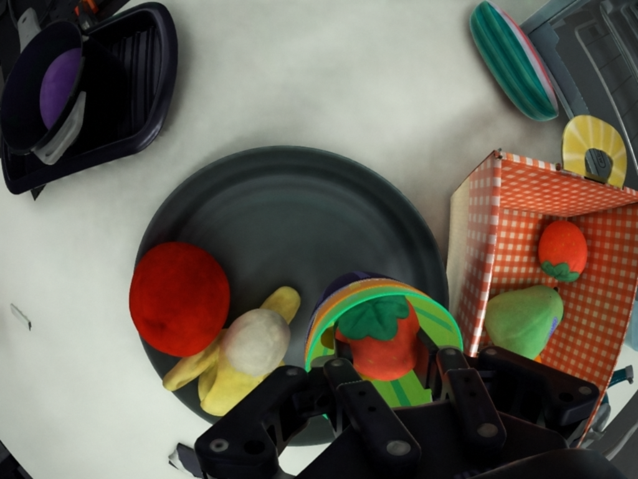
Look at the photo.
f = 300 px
### does the gripper need to shift left to line up with the strawberry plush toy at pixel (567, 243)
No.

### How far should the end effector advance along its axis to be level with the black container at pixel (21, 130) in centimeters?
Approximately 2 cm.

### Sideways, where's the toy watermelon slice at pixel (523, 79) compared to the fingertips in centimeters?
Right: 14 cm.

### What is the depth gap between the gripper fingertips and the strawberry plush toy at pixel (567, 243), along the approach direction only in centimeters?
Approximately 4 cm.

### For alignment with the black container at pixel (21, 130), what lateral step should the arm take in centimeters?
Left: 31 cm.

